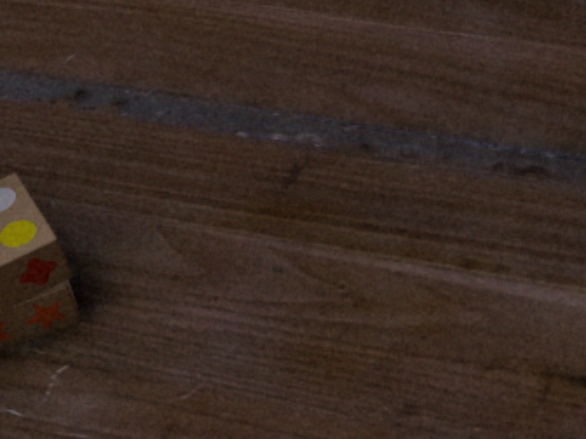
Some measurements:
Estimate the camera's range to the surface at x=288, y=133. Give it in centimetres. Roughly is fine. 54 cm.
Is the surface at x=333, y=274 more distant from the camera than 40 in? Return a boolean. False
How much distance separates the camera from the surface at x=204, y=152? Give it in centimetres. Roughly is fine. 54 cm.
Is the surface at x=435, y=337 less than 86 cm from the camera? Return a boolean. True
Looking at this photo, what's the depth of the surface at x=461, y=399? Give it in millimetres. 420 mm.
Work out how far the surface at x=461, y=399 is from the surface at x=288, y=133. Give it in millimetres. 183 mm.
